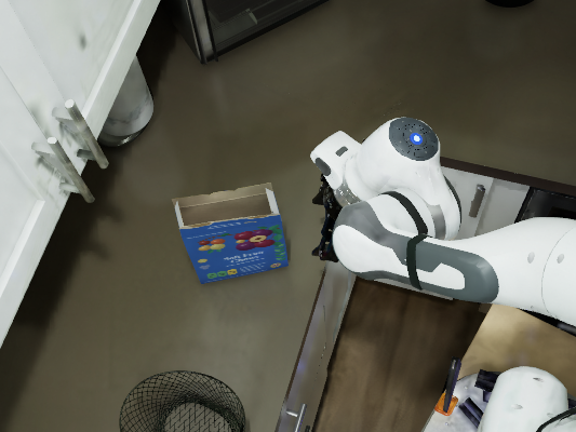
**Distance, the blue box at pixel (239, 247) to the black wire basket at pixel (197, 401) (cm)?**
28 centimeters

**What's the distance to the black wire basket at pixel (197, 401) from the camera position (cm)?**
145 centimeters

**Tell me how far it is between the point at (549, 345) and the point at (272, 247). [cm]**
56 centimeters

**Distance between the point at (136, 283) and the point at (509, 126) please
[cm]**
79 centimeters

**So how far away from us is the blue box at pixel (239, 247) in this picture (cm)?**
143 centimeters

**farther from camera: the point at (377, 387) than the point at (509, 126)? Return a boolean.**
True

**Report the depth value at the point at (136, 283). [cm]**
156 centimeters

